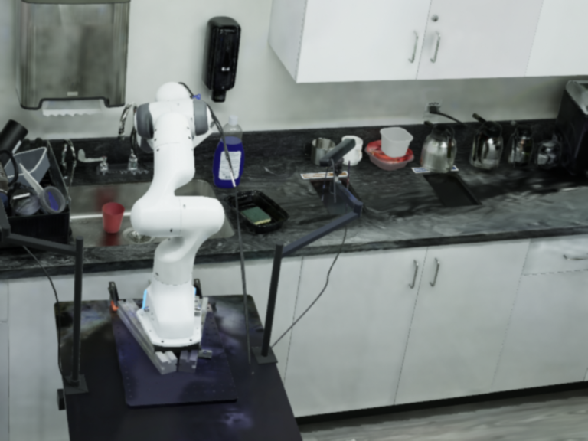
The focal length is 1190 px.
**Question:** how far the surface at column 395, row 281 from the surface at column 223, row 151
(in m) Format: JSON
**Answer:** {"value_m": 0.75}

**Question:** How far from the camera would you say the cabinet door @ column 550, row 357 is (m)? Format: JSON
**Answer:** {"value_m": 4.61}

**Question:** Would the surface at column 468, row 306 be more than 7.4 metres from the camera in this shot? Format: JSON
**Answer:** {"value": false}

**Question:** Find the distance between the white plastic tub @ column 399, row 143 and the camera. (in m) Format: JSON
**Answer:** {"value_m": 4.38}

